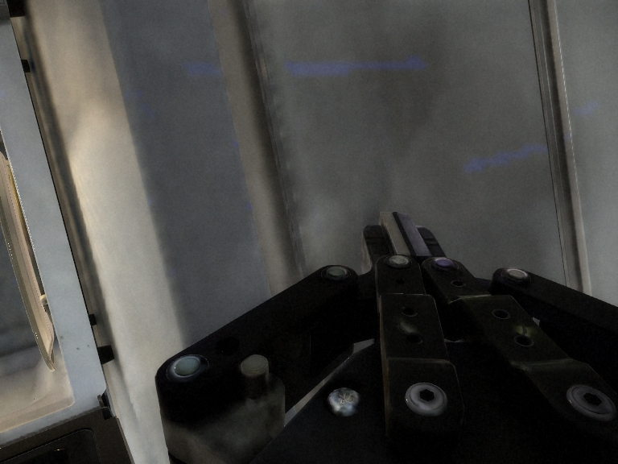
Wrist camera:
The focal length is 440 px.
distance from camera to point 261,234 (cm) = 18.2
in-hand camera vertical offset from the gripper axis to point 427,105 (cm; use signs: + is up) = 4.0
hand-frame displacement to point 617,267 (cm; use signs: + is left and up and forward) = (-17.4, -7.2, 10.4)
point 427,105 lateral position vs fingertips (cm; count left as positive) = -2.3
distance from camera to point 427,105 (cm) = 20.3
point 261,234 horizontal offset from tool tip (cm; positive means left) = 5.1
